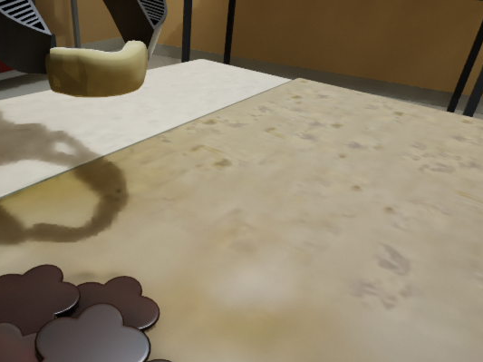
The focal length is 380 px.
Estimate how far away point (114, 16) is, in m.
0.22
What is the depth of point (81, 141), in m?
0.30
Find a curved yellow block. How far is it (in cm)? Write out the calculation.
Position in the image: (115, 71)
Opposite edges: (47, 75), (146, 66)
Size in the image = sqrt((146 - 47)**2 + (75 - 66)**2) = 99 px
True size ~ 4.7 cm
Depth = focal length * true size / size in the image = 380 * 4.7 / 99 = 18.0 cm
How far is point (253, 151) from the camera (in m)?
0.31
